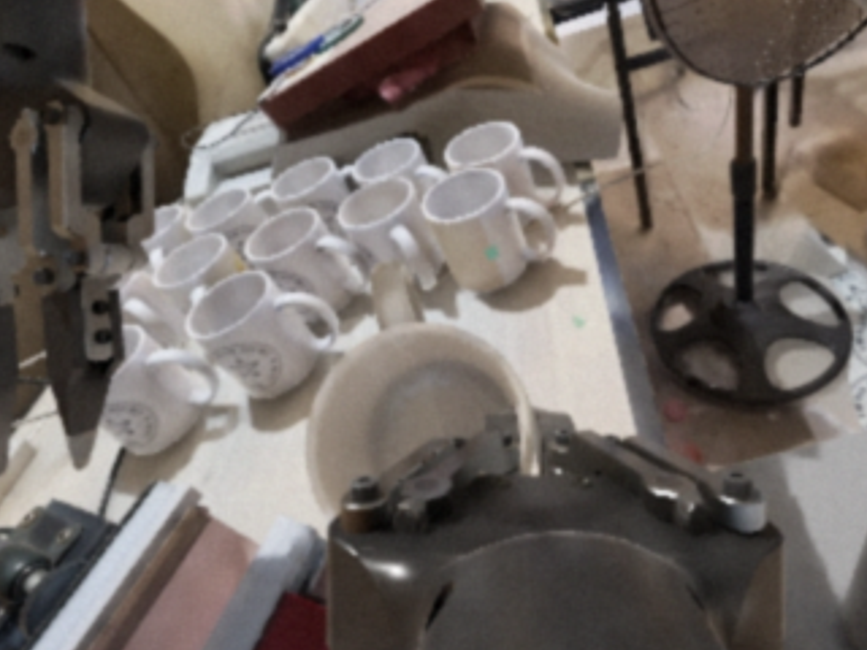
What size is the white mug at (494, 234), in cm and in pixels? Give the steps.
Actual span: about 12.2 cm
Opposite edges: (458, 173), (519, 275)
Span in pixels = sqrt((519 - 458)^2 + (275 - 173)^2) = 119 px
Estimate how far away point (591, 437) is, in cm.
14.3
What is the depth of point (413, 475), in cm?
12.5
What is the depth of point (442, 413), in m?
0.284
